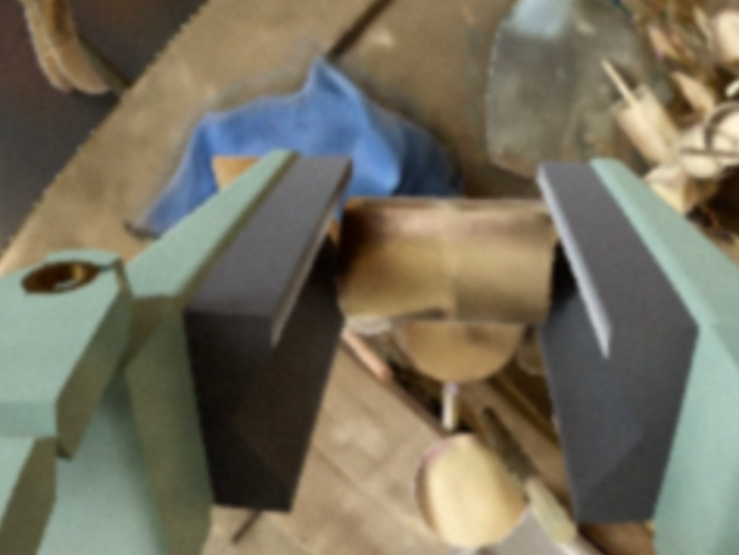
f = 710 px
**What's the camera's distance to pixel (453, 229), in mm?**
Depth: 86 millimeters.

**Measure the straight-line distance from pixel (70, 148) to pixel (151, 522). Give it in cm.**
Just about 117.0 centimeters.

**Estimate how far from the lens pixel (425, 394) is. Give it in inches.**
Roughly 11.6 inches from the viewpoint.

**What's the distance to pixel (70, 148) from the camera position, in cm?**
The depth is 109.1 centimeters.

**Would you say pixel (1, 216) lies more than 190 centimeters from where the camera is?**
no

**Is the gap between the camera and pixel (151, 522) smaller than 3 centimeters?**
no

